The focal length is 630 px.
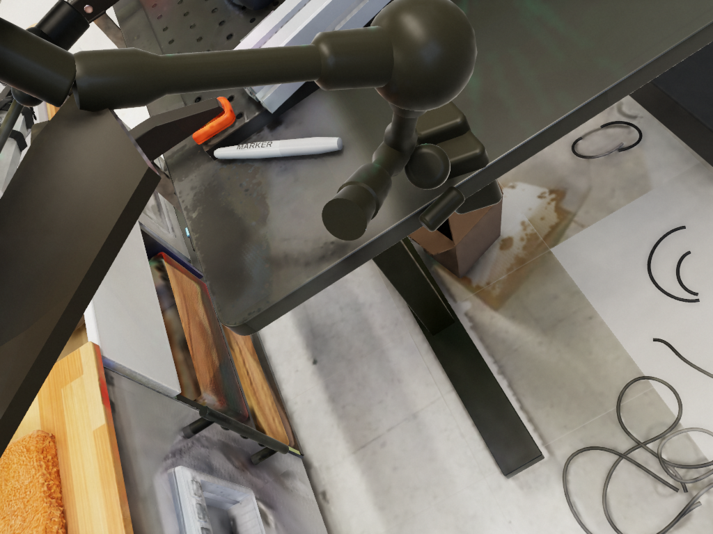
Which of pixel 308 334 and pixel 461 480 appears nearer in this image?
pixel 461 480

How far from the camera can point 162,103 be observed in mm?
582

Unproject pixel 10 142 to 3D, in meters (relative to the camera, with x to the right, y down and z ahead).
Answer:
(-0.385, -0.139, 0.702)

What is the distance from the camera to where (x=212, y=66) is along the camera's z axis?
22.2 centimetres

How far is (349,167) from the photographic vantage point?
0.453 meters

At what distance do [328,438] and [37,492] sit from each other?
24.72 inches

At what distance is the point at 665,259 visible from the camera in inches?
41.90

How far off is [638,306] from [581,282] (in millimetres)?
102

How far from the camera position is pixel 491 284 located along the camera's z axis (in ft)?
3.834

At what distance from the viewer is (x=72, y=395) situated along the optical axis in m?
0.658

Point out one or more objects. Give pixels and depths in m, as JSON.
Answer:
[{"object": "marker pen", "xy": [270, 148], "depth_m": 0.478}]

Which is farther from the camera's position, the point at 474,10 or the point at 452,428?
the point at 452,428

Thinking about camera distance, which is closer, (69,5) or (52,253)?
(52,253)

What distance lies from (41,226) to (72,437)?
509 millimetres

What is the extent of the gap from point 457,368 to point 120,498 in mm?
635

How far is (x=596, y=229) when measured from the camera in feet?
3.734

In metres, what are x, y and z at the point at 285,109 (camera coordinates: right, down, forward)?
(-0.057, -0.127, 0.507)

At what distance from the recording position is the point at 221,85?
0.744ft
